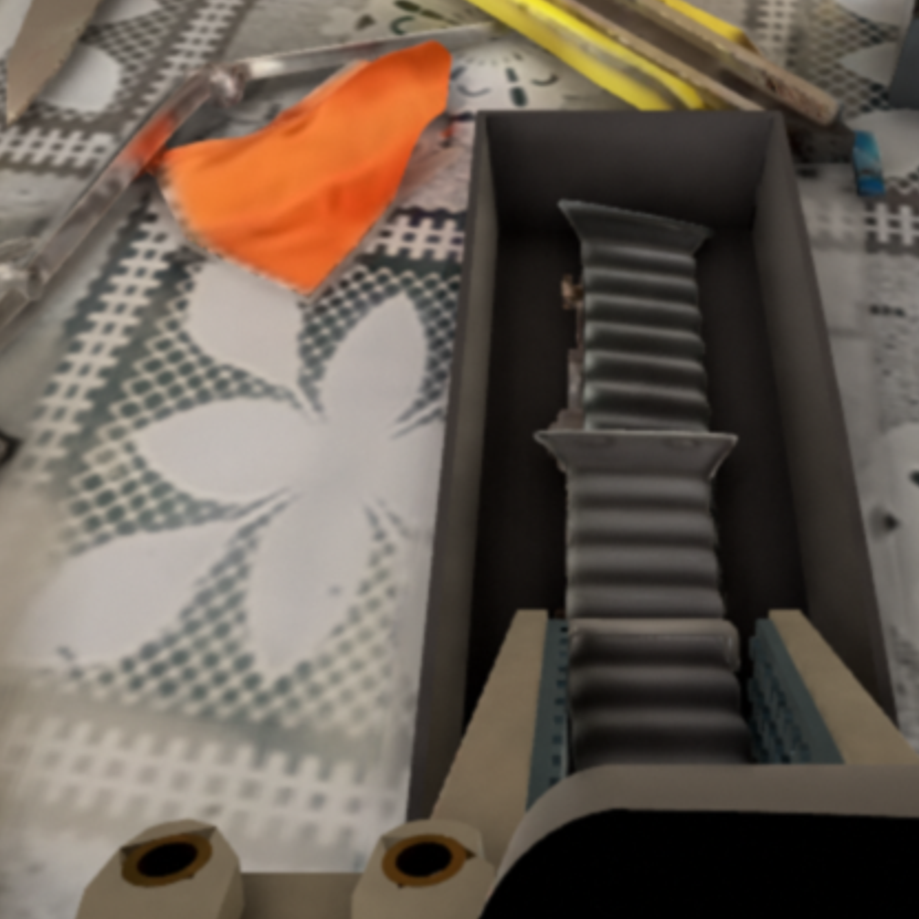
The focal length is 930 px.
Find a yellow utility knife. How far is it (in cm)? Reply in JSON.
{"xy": [716, 74], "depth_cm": 22.8}
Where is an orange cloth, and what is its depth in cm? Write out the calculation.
Position in the image: (290, 222)
Opposite edges: (207, 250), (395, 50)
Apparent size = √((395 − 207)² + (250 − 50)²) = 274 px
Physical size ≈ 6.1 cm
Distance = focal length × physical size ÷ apparent size = 930 × 6.1 ÷ 274 = 20.7 cm
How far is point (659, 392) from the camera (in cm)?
17.4
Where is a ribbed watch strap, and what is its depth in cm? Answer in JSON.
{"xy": [650, 619], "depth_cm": 13.3}
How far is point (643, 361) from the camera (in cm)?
17.7
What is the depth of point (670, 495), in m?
0.153
